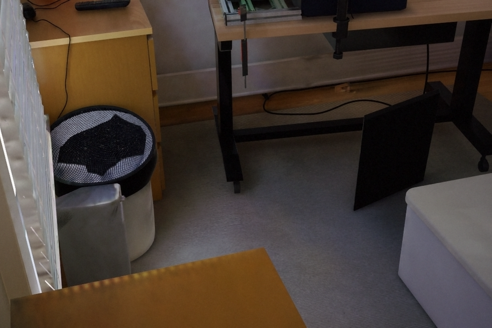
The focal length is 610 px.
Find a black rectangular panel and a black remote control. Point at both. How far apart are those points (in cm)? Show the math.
Black rectangular panel: at (397, 133), depth: about 236.6 cm
Black remote control: at (80, 6), depth: about 233.4 cm
Offset across the image: about 131.2 cm
Depth offset = 236.6 - 233.4 = 3.2 cm
Distance = sqrt(offset across the image^2 + depth offset^2) = sqrt(131.2^2 + 3.2^2) = 131.2 cm
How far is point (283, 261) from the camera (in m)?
2.242
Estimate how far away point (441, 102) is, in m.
2.927
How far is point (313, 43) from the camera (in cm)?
332.1
